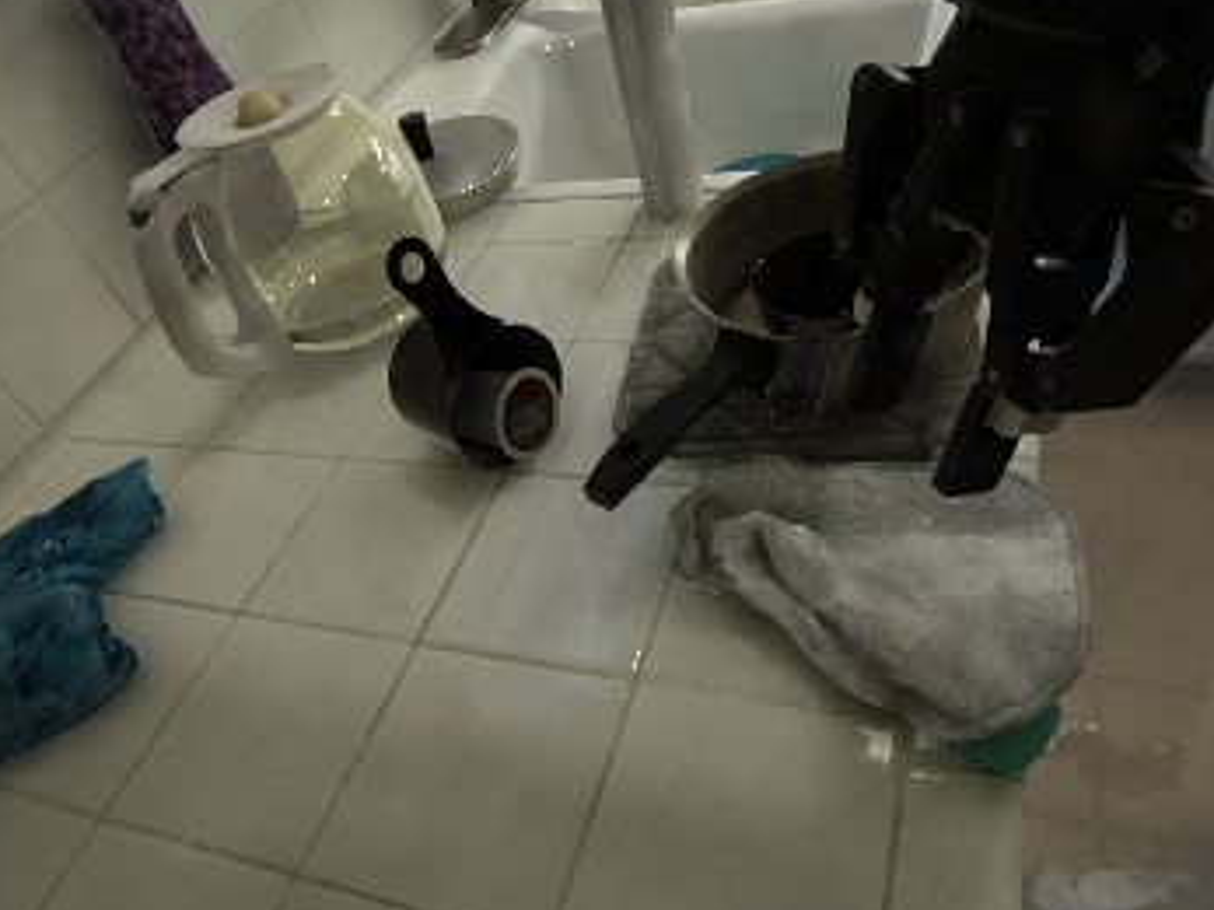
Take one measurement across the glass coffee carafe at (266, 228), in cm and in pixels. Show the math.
True size ≈ 18.0 cm
Opposite edges: (140, 279), (419, 167)
Size in the image = sqrt((419 - 140)^2 + (279 - 167)^2) = 301 px
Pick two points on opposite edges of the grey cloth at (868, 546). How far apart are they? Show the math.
True size ≈ 16.5 cm
Opposite edges: (727, 468), (1084, 666)
Size in the image = sqrt((1084 - 727)^2 + (666 - 468)^2) = 408 px
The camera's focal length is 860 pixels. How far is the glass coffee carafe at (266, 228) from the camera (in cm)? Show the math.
Depth = focal length * true size / size in the image = 860 * 18.0 / 301 = 51.4 cm
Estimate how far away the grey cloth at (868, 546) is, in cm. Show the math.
Depth = focal length * true size / size in the image = 860 * 16.5 / 408 = 34.8 cm
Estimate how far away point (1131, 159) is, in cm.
19.6
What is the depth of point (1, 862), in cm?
38.3
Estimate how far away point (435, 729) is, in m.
0.376
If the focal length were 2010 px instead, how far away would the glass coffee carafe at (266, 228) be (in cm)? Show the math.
Depth = focal length * true size / size in the image = 2010 * 18.0 / 301 = 120.2 cm
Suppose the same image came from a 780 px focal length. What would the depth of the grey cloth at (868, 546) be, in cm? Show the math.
Depth = focal length * true size / size in the image = 780 * 16.5 / 408 = 31.5 cm
